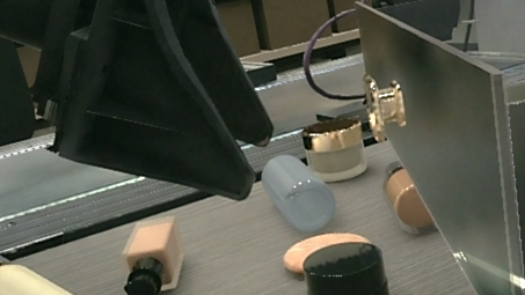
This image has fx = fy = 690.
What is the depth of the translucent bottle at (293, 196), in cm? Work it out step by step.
True span ≈ 4.0 cm
Edges: (280, 210), (315, 174)
Span in the image = √((315 − 280)² + (210 − 174)²) = 50 px
Depth = focal length × true span / span in the image = 690 × 4.0 / 50 = 55.2 cm
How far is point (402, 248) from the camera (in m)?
0.47
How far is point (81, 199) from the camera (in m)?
0.74
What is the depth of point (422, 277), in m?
0.42
